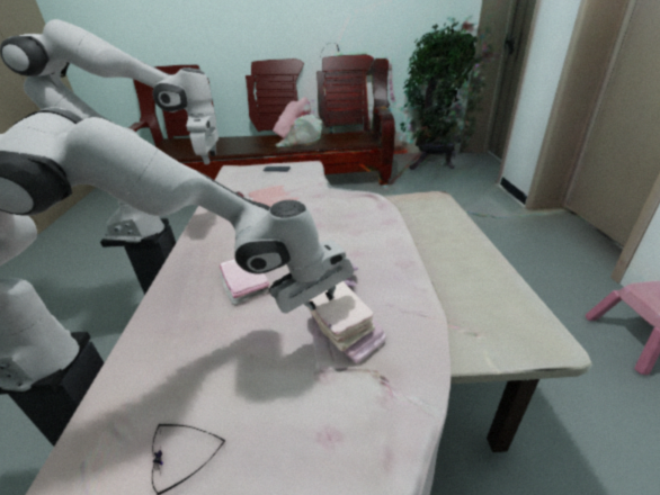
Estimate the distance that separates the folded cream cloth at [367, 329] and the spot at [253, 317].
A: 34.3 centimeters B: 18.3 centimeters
A: 34.3 centimeters
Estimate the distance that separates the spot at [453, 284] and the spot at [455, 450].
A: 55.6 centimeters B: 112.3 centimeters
A: 55.6 centimeters
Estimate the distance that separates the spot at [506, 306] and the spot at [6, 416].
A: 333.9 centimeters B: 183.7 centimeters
B: 183.7 centimeters
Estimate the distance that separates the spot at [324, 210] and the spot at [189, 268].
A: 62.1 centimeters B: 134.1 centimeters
A: 62.1 centimeters
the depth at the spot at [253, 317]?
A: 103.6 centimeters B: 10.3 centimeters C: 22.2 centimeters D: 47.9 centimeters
A: 103.6 centimeters
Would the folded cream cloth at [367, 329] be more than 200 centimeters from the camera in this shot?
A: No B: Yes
A: No
